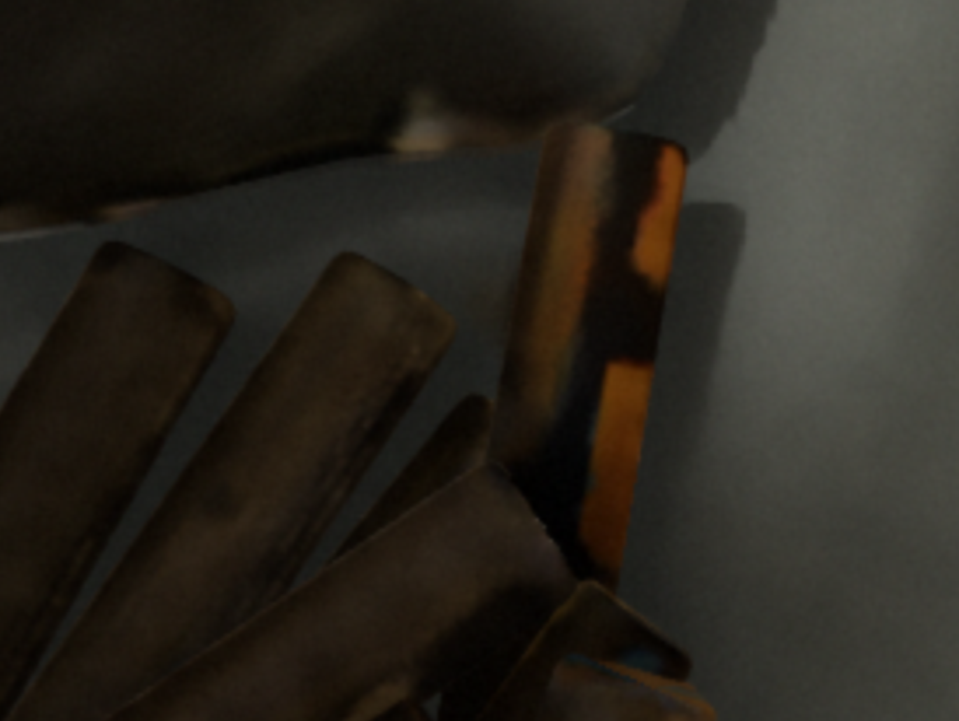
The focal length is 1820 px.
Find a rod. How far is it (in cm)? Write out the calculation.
Location: (589, 477)
Opposite edges: (508, 342), (654, 367)
Size in pixels = sqrt((654 - 508)^2 + (367 - 342)^2) = 148 px
Real size: about 1.6 cm
Distance from the camera = focal length * real size / size in pixels = 1820 * 1.6 / 148 = 19.7 cm
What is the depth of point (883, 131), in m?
0.222
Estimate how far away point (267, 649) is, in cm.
18.5
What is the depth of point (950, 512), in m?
0.211
